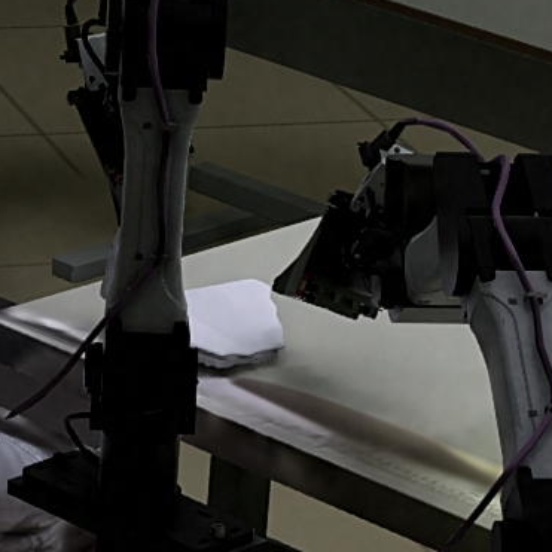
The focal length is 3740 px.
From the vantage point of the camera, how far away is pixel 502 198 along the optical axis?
288.1cm

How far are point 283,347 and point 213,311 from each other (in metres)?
0.09

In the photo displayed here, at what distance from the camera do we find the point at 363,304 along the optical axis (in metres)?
3.23

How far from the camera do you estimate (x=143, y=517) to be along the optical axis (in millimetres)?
2914

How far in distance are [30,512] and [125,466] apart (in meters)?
0.28

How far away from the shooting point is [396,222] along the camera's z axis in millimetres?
3124

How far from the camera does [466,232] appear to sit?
2803 millimetres

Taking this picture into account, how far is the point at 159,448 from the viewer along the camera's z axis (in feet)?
9.53

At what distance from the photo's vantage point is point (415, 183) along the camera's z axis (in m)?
3.10

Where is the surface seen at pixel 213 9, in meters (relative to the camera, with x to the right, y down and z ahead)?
(-0.048, -0.203, 2.850)

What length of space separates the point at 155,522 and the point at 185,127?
31.0 cm

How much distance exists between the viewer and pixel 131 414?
9.498 ft

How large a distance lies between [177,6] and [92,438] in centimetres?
219.6

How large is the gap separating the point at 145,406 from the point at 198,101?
24.3cm

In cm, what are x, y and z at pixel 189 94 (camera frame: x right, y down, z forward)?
(-6.6, -13.8, 284.6)

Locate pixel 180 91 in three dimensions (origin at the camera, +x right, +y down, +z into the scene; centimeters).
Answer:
(-7.2, -14.0, 284.8)

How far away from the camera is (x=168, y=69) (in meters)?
2.85
